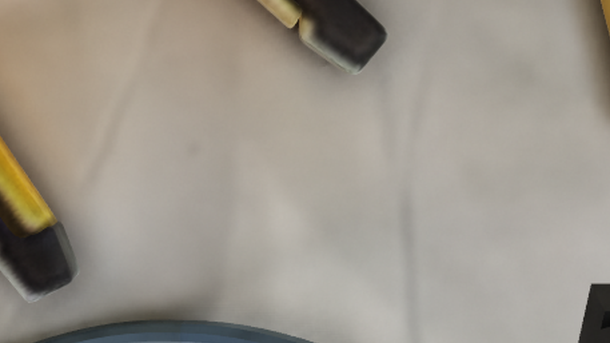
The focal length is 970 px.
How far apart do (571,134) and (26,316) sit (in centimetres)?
11.1

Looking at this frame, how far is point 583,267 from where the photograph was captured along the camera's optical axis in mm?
191

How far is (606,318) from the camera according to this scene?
0.282 ft

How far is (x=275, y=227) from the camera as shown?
7.34 inches

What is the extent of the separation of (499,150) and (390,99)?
2.3cm

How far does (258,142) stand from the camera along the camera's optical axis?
7.24 inches

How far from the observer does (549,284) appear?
0.191 meters

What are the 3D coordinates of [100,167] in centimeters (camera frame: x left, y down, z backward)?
(3.9, -0.1, -18.3)

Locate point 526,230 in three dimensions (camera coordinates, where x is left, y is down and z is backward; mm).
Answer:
(-43, 11, -189)

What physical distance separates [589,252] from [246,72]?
2.95 inches

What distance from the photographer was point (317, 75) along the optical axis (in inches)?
7.19

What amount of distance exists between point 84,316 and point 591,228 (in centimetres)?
10.0

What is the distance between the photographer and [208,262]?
0.187 m

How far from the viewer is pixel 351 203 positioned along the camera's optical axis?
7.35 inches

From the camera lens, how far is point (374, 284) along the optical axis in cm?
18.9

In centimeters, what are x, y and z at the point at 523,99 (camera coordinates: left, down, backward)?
(-4.1, -1.4, -18.6)

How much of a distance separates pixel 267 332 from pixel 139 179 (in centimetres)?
3.8

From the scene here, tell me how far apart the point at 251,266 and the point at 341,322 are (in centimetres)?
2.1
